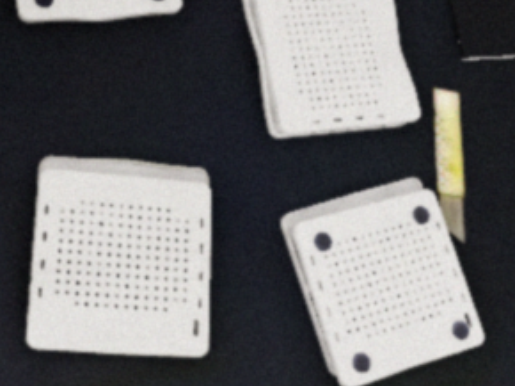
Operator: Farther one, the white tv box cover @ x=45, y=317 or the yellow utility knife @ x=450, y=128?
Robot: The yellow utility knife is farther.
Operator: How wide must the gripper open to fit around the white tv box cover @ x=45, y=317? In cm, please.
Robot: 10.4 cm
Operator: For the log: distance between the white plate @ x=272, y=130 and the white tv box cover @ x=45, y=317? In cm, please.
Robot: 18.5 cm or so.
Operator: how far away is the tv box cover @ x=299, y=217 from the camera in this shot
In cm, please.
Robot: 63.2 cm from the camera.
